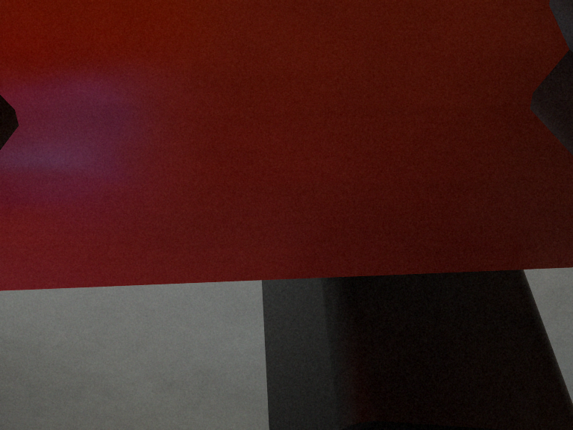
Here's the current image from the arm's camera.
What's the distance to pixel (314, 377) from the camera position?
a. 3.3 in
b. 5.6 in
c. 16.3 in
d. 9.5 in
c.
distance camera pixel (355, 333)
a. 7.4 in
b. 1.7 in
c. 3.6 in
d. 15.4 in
d.
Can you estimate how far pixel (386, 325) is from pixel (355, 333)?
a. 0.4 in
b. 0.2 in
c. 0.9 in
c.
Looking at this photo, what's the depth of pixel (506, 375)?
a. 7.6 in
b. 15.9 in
b.
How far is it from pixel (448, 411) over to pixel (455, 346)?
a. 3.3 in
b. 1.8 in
b.
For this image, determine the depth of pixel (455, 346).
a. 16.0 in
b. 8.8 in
a.
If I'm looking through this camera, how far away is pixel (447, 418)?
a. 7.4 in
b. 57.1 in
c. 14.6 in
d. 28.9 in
c.
